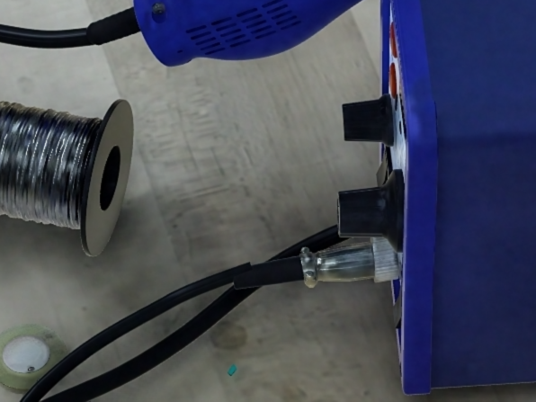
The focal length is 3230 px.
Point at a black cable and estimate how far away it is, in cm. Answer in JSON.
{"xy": [79, 355], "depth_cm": 107.2}
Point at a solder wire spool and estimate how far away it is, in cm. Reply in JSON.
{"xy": [22, 140], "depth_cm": 109.9}
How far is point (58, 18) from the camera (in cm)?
119.9
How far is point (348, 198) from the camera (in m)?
1.049
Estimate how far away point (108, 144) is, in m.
1.100
